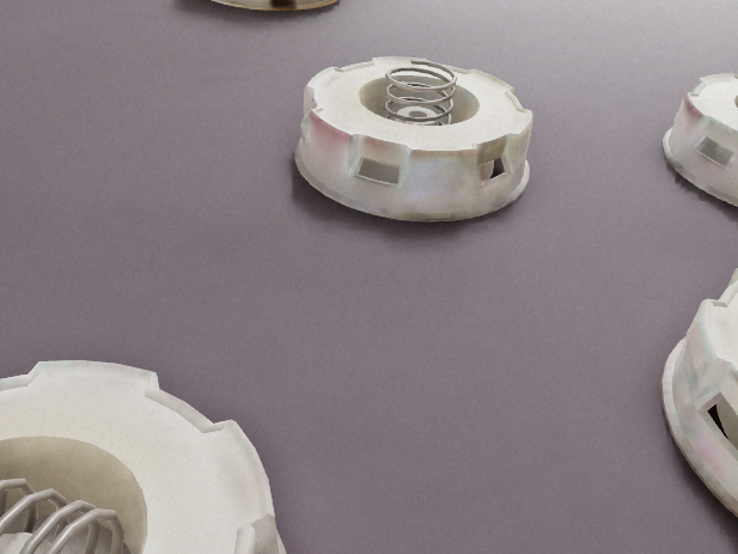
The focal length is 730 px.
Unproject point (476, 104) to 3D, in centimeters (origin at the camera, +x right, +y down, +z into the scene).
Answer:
(2.9, -4.7, 19.5)

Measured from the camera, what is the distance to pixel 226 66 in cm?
25.1

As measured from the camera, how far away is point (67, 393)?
4.19 inches

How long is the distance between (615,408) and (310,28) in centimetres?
21.0

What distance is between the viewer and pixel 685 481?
119 mm

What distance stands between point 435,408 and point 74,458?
59mm

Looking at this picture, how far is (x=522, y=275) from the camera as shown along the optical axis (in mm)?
163

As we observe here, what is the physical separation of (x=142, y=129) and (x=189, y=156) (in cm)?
2.1

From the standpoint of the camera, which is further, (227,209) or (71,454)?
(227,209)

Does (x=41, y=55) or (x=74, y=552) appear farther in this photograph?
(x=41, y=55)

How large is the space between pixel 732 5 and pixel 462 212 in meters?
0.279

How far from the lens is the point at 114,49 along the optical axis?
25.6 centimetres

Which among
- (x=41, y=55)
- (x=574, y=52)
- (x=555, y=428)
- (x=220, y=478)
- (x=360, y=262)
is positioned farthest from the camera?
(x=574, y=52)

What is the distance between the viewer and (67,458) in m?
0.101

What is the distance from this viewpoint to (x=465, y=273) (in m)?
0.163

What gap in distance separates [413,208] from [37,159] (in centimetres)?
9.7

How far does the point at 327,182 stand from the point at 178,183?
0.122 feet

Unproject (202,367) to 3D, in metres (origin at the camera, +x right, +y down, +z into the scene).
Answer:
(-0.030, 0.016, 0.136)

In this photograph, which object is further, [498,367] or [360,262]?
[360,262]

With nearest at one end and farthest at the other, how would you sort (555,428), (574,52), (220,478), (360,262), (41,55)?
(220,478)
(555,428)
(360,262)
(41,55)
(574,52)

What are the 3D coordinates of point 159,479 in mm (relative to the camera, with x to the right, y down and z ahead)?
(-26, 25, 95)

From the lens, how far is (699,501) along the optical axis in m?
0.116

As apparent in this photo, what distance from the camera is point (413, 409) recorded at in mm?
130
